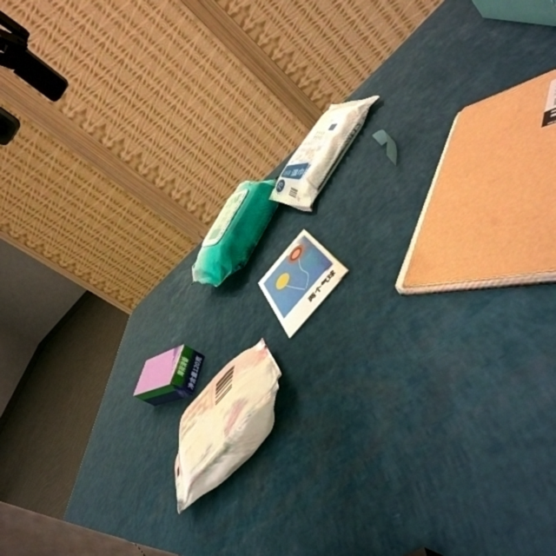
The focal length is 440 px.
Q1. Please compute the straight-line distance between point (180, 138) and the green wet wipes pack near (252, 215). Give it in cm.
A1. 67.7

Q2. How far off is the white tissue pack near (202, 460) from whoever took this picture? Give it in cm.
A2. 40.9

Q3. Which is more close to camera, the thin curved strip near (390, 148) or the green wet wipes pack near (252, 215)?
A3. thin curved strip

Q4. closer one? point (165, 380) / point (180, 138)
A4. point (165, 380)

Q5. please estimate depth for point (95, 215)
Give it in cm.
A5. 127.2

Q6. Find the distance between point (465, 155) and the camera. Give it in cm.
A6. 40.7

